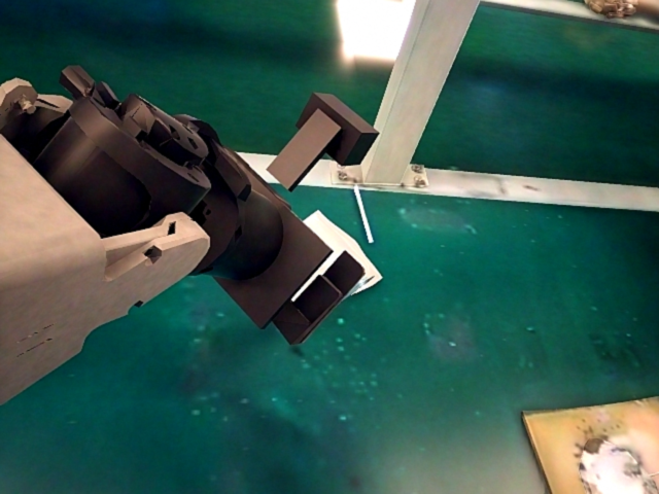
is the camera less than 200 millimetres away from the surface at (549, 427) nope
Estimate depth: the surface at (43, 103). 213 millimetres
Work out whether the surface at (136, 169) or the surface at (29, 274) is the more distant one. the surface at (136, 169)
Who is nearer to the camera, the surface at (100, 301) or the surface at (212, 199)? the surface at (100, 301)
